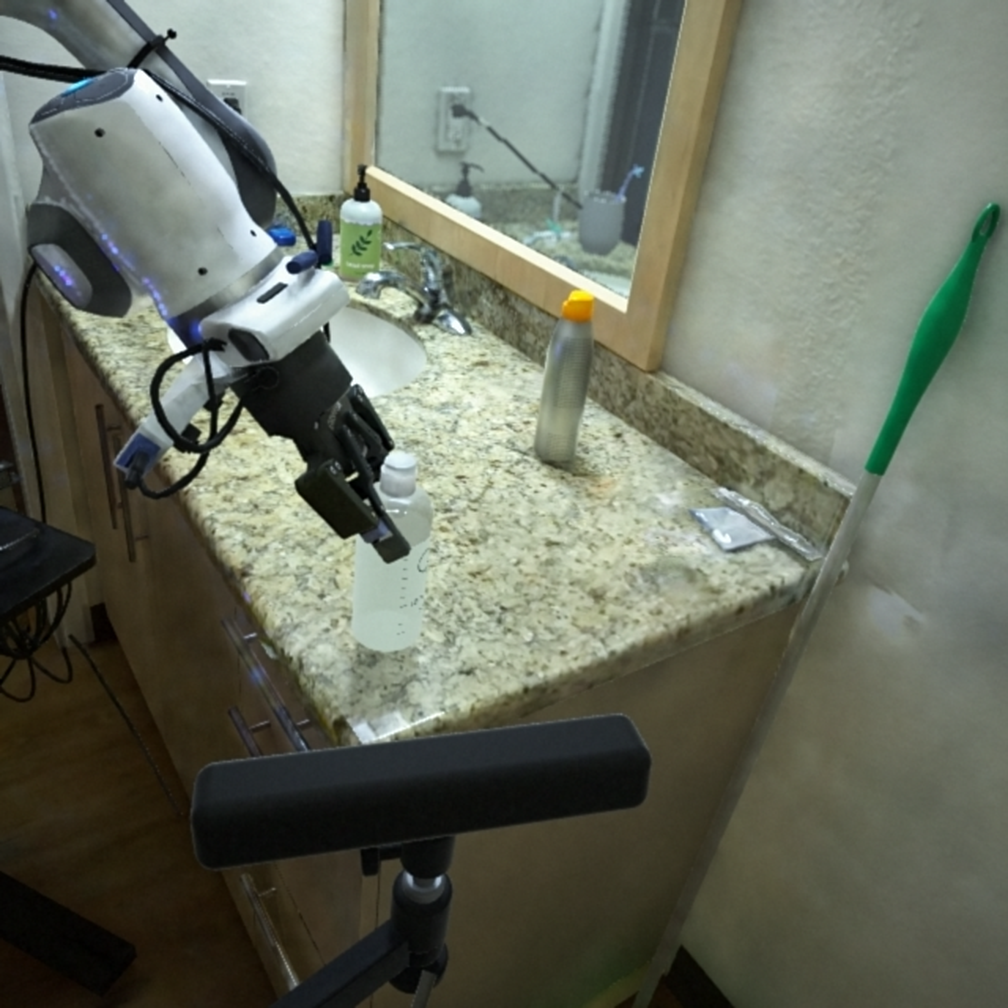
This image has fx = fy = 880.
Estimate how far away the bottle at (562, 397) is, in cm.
103.7
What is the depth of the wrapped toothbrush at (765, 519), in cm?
100.6
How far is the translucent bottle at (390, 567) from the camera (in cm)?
67.2
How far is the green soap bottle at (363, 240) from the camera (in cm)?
145.2
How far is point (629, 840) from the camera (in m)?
1.057
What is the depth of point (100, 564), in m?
1.746
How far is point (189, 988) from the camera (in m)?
1.291
